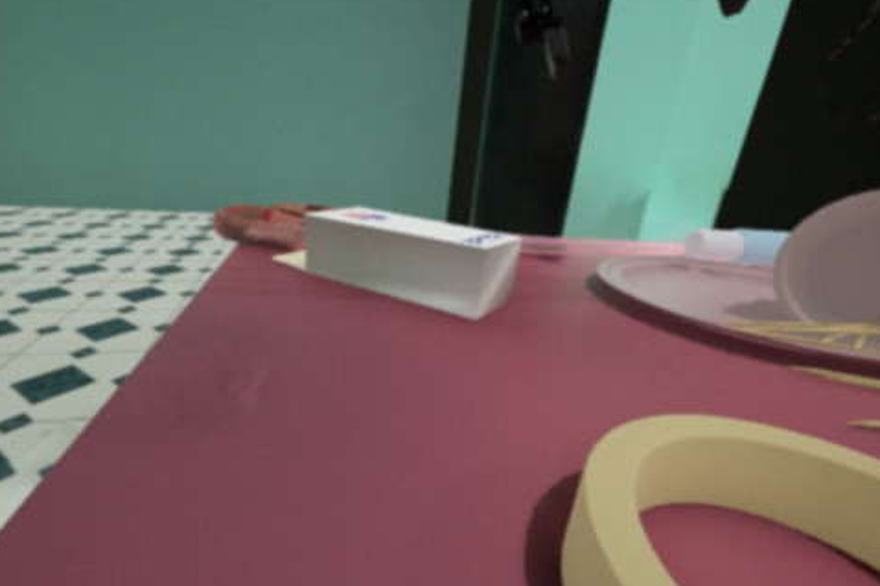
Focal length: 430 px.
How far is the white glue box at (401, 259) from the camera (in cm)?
21.9
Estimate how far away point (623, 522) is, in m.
0.066
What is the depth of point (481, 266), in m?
0.179
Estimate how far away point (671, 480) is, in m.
0.091
